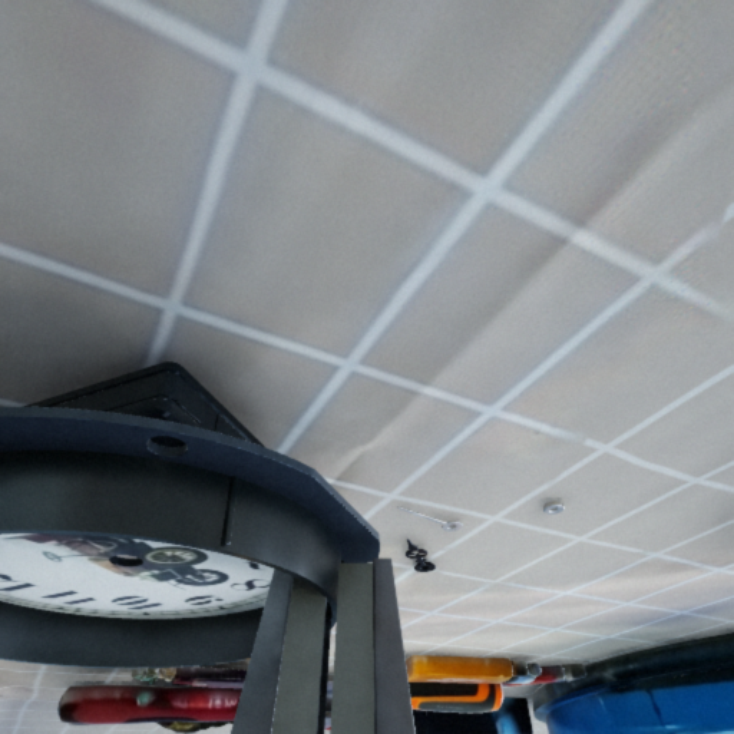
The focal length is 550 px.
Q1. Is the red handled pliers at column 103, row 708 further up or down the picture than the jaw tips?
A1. The red handled pliers at column 103, row 708 is further down in the picture.

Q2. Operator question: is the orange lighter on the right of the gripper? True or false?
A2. True

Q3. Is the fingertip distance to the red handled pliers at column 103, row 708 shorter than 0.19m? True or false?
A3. False

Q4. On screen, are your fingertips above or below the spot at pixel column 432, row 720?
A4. In the frame, the fingertips are above the spot at pixel column 432, row 720.

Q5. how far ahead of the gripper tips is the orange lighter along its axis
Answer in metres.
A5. 0.124m in the pointing direction.

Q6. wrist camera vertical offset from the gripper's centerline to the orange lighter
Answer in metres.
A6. Moving 0.235m down aligns it.

